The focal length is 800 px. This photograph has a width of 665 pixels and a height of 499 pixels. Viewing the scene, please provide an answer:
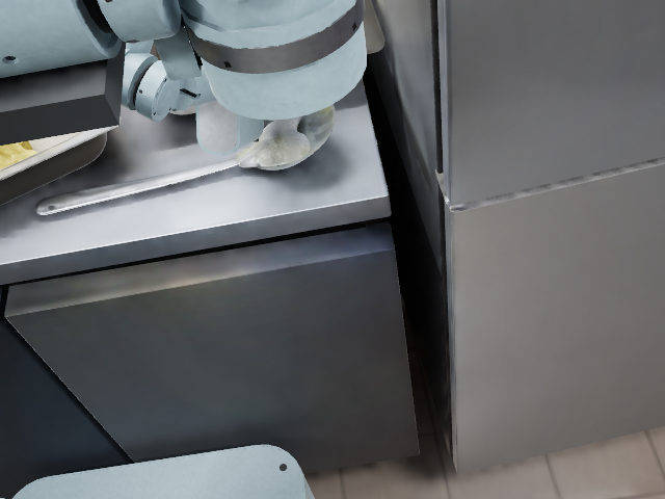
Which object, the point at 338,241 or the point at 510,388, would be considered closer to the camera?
the point at 338,241

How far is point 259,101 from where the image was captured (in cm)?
38.4

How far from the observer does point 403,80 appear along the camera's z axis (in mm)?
953

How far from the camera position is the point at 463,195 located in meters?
0.82

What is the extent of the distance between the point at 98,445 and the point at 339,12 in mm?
1101

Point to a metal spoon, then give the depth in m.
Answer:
(291, 136), 0.948 m

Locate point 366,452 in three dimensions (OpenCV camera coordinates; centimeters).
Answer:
(6.2, 37.0, 145.2)

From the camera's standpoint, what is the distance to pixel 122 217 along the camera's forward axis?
96.1 centimetres

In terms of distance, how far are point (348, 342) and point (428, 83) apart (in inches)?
18.02

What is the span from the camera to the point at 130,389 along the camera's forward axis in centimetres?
116.5

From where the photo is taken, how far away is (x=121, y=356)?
1.09 metres

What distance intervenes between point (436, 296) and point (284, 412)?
335 mm

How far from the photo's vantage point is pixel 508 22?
0.65 meters

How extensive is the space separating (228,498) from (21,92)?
0.98 m

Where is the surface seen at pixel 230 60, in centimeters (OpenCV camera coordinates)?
(-4.7, -8.7, 36.7)

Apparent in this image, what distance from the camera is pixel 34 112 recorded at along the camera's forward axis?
0.38 metres

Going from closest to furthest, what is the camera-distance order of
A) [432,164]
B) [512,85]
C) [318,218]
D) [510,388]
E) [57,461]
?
[512,85]
[432,164]
[318,218]
[510,388]
[57,461]

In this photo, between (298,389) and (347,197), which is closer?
(347,197)
